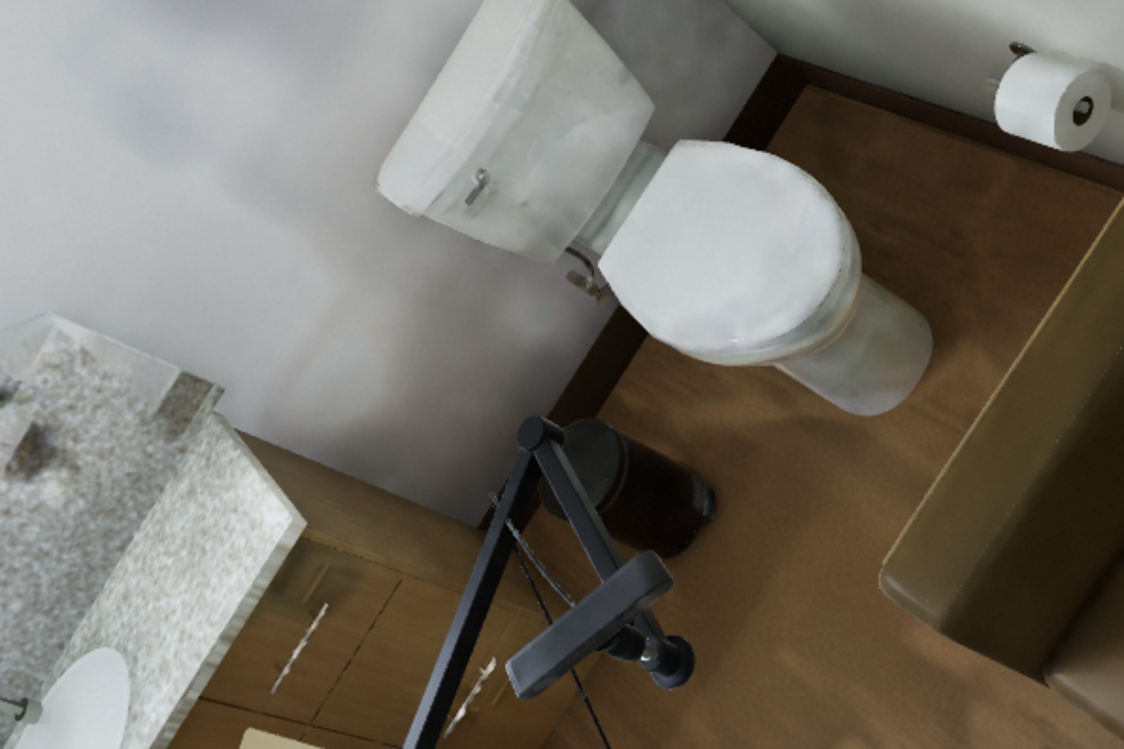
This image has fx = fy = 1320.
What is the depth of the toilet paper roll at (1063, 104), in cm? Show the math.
Actual span ≈ 15.6 cm
Edge pixels: (999, 83), (1106, 118)
Span in pixels = √((1106 - 999)² + (118 - 83)²) = 113 px
Depth = focal length · actual span / span in pixels = 1320 · 15.6 / 113 = 182.2 cm
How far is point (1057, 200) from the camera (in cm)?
237.5
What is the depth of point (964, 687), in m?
2.13
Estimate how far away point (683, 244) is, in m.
2.33
